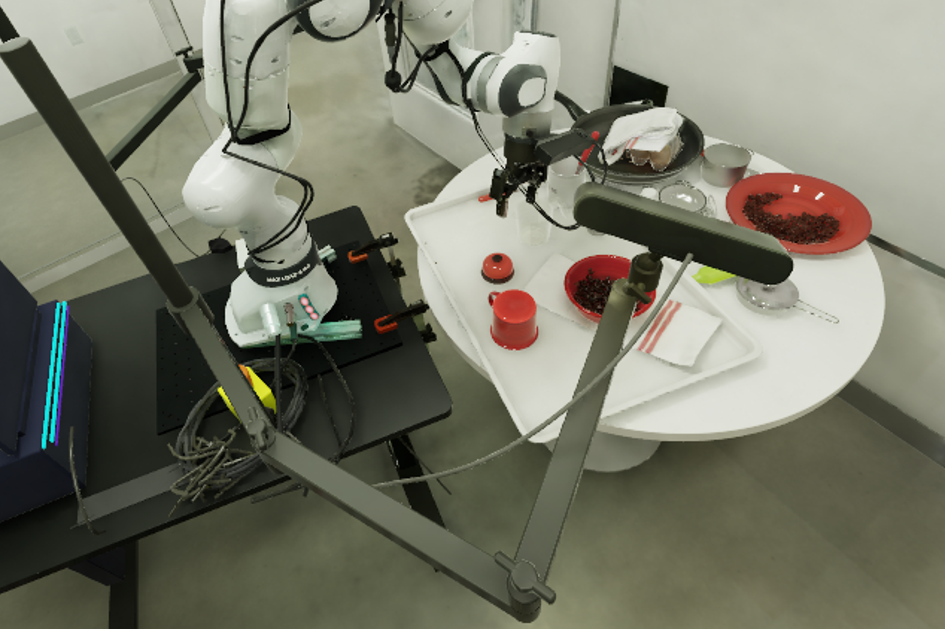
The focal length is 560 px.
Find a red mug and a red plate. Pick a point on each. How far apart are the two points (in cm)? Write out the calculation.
Red mug: pixel (509, 324), depth ~ 101.6 cm
Red plate: pixel (833, 197), depth ~ 119.4 cm
Difference across the image ~ 77.1 cm
Depth difference = 119.4 - 101.6 = 17.8 cm
Distance = sqrt(difference across the image**2 + depth difference**2) = sqrt(77.1**2 + 17.8**2) = 79.1 cm
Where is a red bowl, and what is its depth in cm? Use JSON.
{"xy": [610, 263], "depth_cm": 111.4}
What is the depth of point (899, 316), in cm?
137.0
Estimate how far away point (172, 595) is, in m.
1.522
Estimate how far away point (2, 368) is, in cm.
87.0
